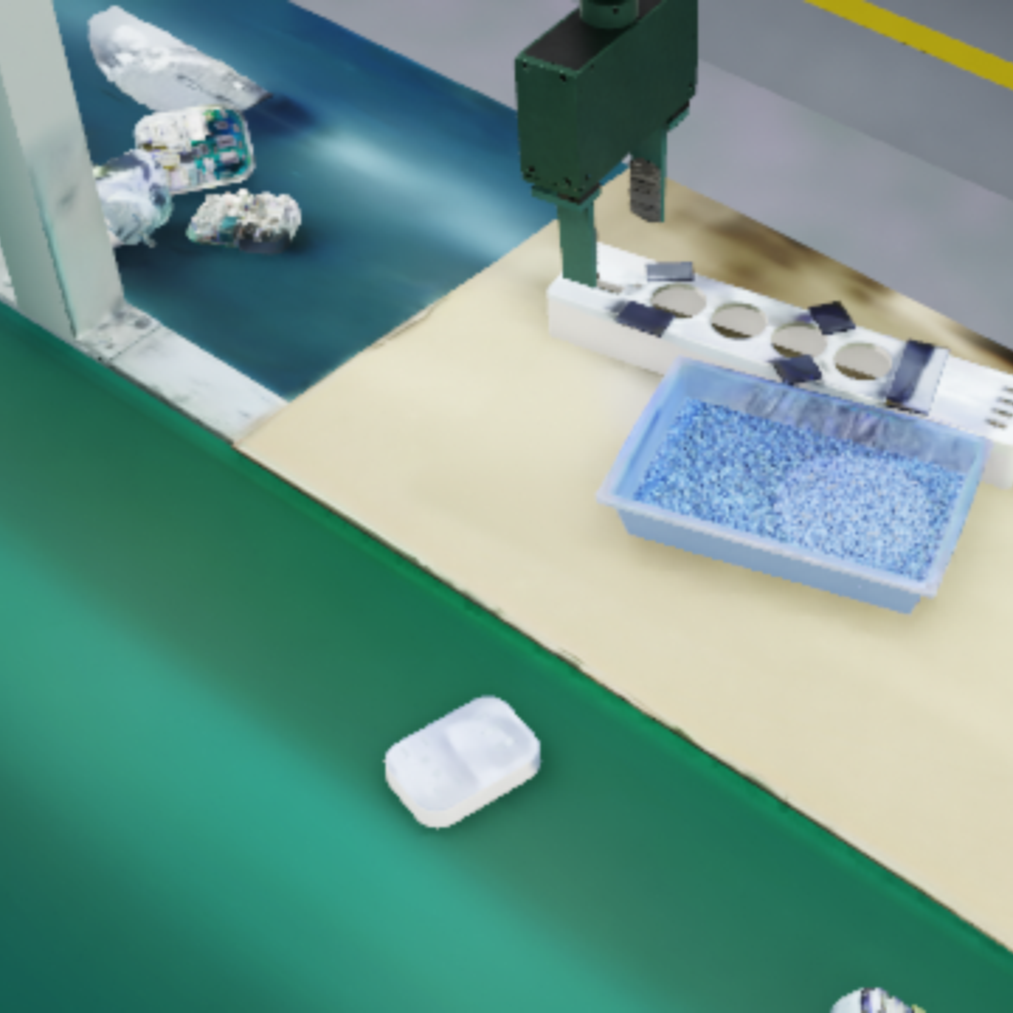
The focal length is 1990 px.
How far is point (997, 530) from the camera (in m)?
1.309
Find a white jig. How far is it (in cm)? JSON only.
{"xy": [640, 327], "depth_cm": 136.9}
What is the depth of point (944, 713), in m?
1.200
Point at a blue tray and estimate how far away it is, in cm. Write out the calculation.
Location: (755, 558)
Edge pixels: (630, 435), (962, 530)
Size in pixels = √((962 - 630)² + (530 - 435)²) = 345 px
Real size ≈ 22.4 cm
Distance = focal length × real size / size in pixels = 1990 × 22.4 / 345 = 129.2 cm
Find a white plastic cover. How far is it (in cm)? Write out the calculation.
Location: (465, 755)
Edge pixels: (399, 799), (525, 723)
Size in pixels = √((525 - 399)² + (799 - 723)²) = 147 px
Real size ≈ 8.5 cm
Distance = focal length × real size / size in pixels = 1990 × 8.5 / 147 = 115.1 cm
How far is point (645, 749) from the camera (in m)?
1.181
